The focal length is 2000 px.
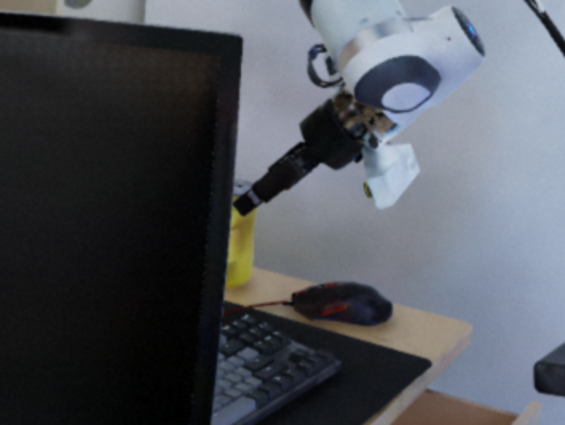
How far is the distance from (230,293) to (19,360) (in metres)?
0.904

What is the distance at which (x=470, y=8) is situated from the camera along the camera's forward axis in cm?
263.1

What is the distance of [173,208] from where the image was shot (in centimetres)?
148.4

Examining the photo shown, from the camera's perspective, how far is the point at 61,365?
1518mm

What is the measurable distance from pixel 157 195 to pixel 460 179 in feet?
4.161

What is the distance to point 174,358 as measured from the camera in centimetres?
151.1

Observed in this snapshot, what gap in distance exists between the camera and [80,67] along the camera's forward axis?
57.72 inches

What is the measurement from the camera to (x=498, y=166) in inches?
105.39

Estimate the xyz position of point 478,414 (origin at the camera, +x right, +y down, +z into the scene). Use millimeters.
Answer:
(228, 235, 2342)

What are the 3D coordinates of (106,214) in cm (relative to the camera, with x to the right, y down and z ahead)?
(-13.2, 0.2, 148.9)

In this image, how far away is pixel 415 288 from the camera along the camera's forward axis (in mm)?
2781

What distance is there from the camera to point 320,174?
9.175ft

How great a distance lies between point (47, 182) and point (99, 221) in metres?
0.049

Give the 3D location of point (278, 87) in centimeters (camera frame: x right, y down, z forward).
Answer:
(-0.6, -17.5, 278.6)

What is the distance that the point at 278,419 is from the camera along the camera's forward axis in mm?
2093

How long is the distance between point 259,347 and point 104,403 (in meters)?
0.666
